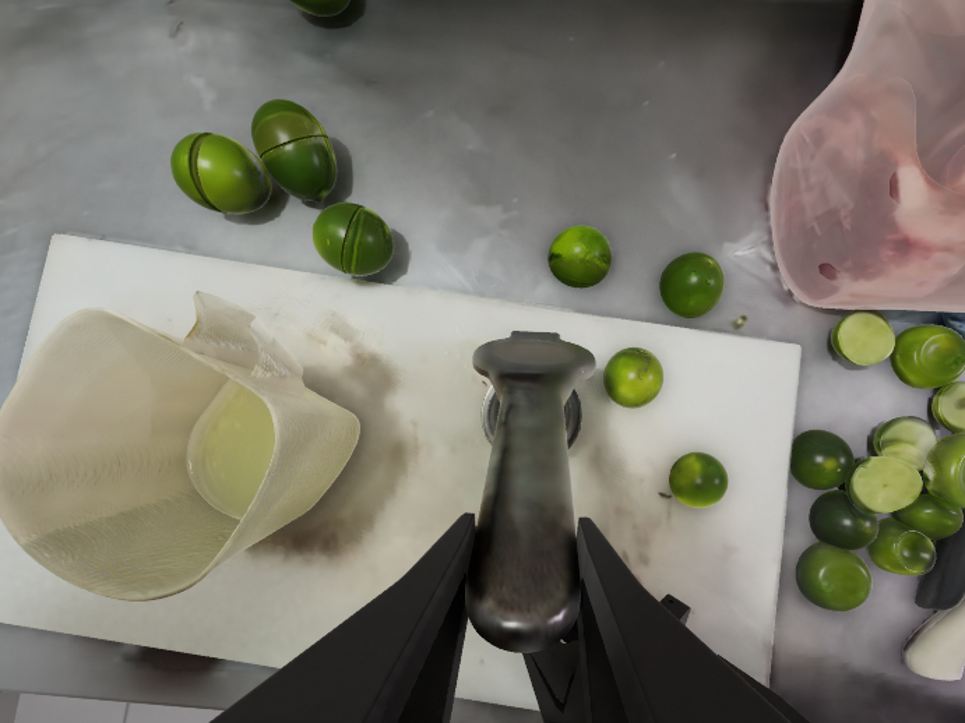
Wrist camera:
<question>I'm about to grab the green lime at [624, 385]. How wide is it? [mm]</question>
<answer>around 42 millimeters</answer>
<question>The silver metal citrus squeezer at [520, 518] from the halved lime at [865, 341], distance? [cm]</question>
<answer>around 32.0 centimeters</answer>
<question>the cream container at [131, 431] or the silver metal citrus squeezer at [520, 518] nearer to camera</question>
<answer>the silver metal citrus squeezer</answer>
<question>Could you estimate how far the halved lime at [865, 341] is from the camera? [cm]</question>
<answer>around 29.8 centimeters</answer>
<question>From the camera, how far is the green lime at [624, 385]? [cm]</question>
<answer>around 28.8 centimeters</answer>
